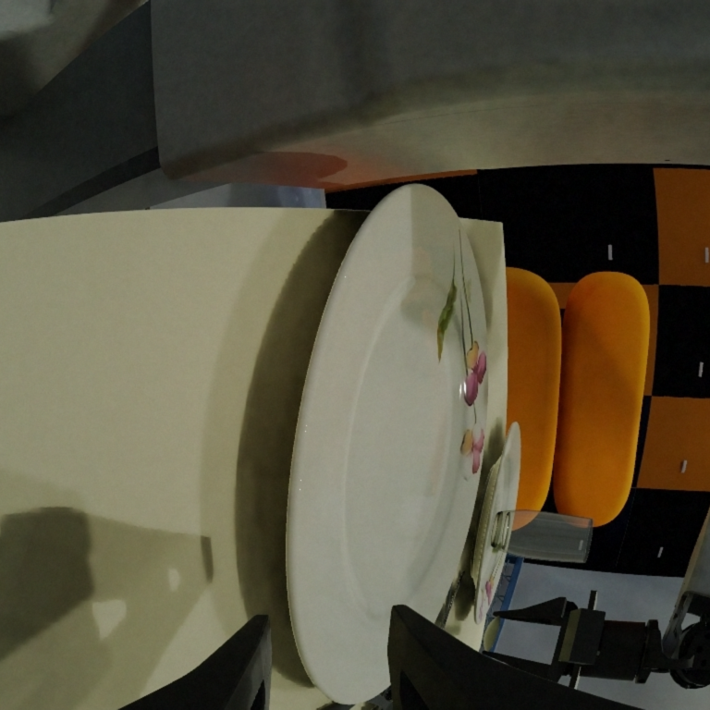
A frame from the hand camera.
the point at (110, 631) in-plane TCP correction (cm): left 5.4, down 1.0
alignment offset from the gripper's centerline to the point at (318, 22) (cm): left 0.2, up 18.0
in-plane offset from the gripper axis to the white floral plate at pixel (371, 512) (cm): right 2.2, down 2.1
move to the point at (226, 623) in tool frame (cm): left 3.2, down 3.1, forward 4.0
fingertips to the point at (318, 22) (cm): 19.5
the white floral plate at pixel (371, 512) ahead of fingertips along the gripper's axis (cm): 10.7
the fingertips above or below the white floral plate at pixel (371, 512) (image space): below
